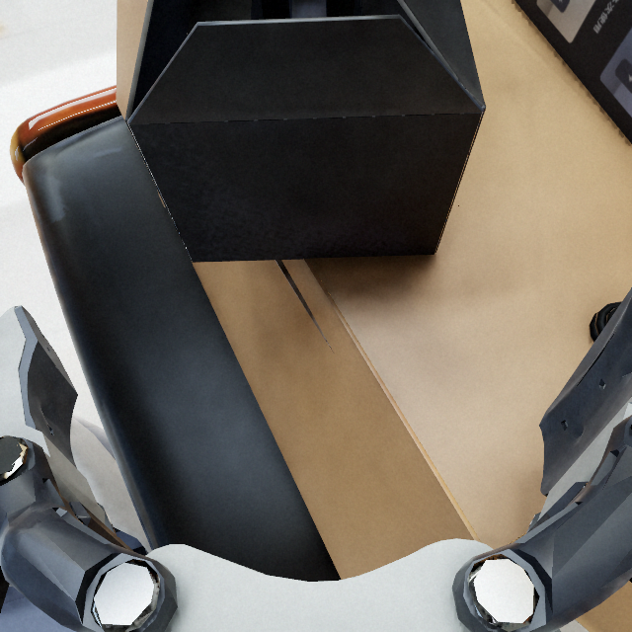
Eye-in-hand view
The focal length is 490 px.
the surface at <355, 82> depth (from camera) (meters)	0.120
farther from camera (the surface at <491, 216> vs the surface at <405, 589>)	surface at <491, 216>
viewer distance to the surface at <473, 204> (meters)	0.200
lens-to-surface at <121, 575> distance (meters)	0.059
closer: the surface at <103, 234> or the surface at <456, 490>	surface at <456, 490>
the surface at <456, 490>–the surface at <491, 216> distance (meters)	0.107
